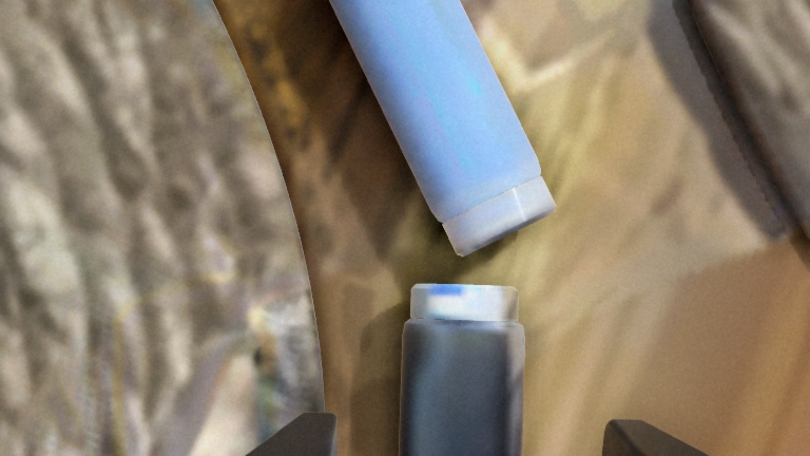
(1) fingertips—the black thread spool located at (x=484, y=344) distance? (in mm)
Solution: 16
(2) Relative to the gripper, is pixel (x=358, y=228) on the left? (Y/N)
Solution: Y.
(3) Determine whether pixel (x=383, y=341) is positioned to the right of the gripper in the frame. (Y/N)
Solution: N.
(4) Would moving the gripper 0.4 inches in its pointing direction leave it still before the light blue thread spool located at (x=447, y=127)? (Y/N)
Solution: Y.
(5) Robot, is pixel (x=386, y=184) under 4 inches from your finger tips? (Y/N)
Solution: Y.
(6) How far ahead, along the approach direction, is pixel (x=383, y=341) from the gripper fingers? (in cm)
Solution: 3.0
